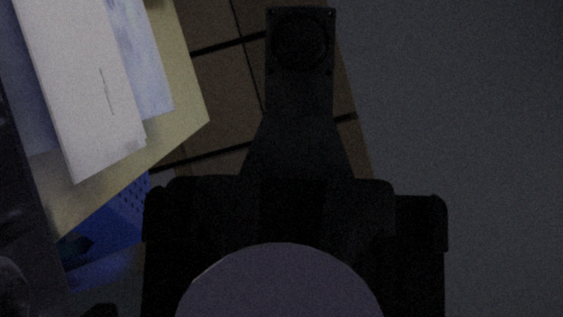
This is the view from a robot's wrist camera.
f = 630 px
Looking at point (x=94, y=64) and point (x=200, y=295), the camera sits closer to point (x=200, y=295).
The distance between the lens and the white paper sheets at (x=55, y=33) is 38.4 cm.
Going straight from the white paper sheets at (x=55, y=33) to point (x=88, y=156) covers 7.7 cm.
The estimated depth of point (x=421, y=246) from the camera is 21.5 cm.
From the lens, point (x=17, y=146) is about 31.4 cm away.
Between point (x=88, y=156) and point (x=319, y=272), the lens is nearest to point (x=319, y=272).
